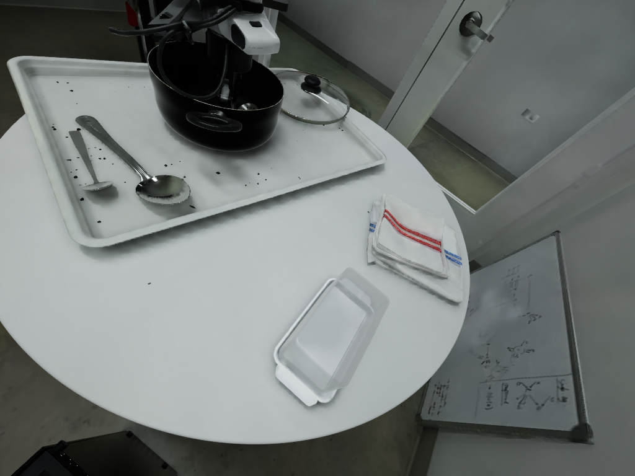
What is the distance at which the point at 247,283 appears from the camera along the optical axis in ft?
1.21

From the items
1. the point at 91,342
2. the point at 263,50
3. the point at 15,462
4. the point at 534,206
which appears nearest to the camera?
the point at 91,342

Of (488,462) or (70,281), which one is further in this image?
(488,462)

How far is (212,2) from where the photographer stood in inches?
13.80

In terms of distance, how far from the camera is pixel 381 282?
0.45 metres

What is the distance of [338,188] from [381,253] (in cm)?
19.5

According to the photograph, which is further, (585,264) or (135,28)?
(135,28)

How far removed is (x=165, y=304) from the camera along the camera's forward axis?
0.32 m

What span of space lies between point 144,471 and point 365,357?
58.3cm

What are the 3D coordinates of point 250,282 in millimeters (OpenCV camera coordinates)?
(-100, 68, 371)

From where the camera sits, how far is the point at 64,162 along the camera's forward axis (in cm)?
37.8

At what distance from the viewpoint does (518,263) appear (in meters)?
1.19

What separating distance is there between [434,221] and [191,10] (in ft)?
1.87

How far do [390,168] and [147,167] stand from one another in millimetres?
570

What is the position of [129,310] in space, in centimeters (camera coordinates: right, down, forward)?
(-23.0, 8.9, 30.1)

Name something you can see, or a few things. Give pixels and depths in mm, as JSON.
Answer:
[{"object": "clear butter dish cover", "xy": [328, 333], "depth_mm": 286}, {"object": "large steel spoon", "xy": [162, 188], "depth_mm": 407}, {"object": "folded towel", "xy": [401, 227], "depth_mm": 500}, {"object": "metal utensil", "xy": [78, 141], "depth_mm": 405}, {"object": "glass lid", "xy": [306, 102], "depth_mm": 661}]

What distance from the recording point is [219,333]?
0.32 m

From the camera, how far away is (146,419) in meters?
0.25
